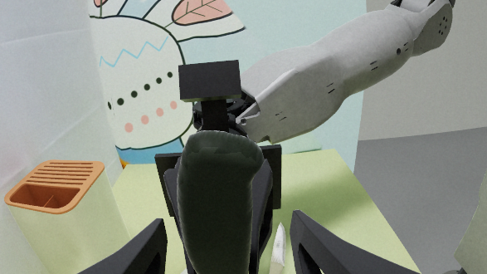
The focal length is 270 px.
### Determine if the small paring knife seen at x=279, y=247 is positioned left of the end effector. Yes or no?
No

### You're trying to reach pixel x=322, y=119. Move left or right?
Right

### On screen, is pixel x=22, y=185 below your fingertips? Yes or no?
No

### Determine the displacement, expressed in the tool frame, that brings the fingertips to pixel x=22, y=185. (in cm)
32.1 centimetres to the left / 14.0 centimetres down / 18.6 centimetres forward

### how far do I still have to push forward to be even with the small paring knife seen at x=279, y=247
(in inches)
9.3 inches

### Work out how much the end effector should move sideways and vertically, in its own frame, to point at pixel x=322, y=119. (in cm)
12.2 centimetres to the right / 3.9 centimetres down

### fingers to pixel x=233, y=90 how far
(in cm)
9.6 centimetres

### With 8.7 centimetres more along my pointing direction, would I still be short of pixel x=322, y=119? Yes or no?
Yes

